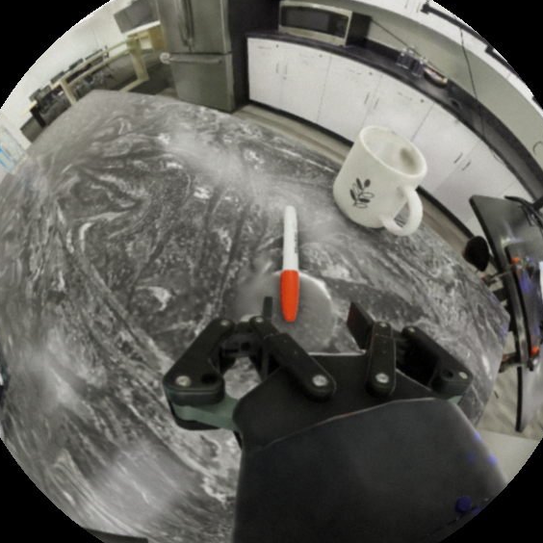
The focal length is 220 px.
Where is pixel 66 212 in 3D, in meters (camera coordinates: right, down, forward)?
(-0.389, -0.114, 0.276)

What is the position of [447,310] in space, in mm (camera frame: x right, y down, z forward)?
(254, 56, 241)

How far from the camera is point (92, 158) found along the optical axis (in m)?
0.322

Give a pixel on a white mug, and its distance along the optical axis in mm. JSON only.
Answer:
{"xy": [367, 169], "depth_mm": 199}

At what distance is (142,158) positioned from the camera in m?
0.313

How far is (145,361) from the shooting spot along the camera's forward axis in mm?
210

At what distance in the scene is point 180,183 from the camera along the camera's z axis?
0.956 feet

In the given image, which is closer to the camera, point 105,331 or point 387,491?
point 387,491

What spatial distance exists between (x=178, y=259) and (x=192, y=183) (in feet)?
0.401

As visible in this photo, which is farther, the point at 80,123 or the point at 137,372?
the point at 80,123

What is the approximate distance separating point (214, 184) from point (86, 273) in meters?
0.234

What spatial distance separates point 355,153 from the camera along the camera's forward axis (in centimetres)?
20.6

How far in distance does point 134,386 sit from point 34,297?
0.902 ft

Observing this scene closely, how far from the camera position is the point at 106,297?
0.231 meters

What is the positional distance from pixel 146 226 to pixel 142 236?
0.61 inches

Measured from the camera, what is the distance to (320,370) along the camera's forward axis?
0.245 feet

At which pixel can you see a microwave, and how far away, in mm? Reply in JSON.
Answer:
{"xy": [346, 38], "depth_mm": 895}

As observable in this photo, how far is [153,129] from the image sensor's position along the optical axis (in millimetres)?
344
